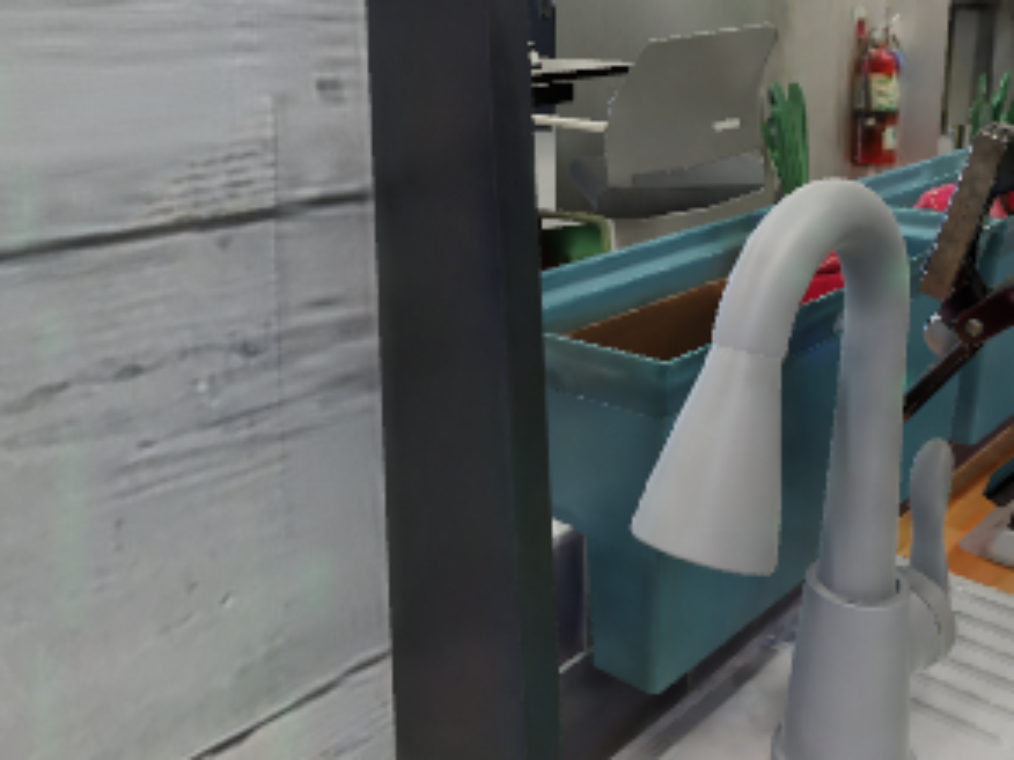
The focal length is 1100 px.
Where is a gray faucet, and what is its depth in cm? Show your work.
Position in the image: (706, 484)
Opposite edges: (762, 575), (785, 198)
Apparent size = √((785 − 762)² + (575 − 198)²) = 378 px
Physical size ≈ 9.8 cm
Depth = focal length × physical size ÷ apparent size = 1100 × 9.8 ÷ 378 = 28.5 cm
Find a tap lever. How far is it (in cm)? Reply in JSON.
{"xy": [921, 494], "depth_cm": 40.2}
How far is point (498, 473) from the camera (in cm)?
22.8
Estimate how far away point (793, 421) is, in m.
0.387
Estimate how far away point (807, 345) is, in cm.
38.4
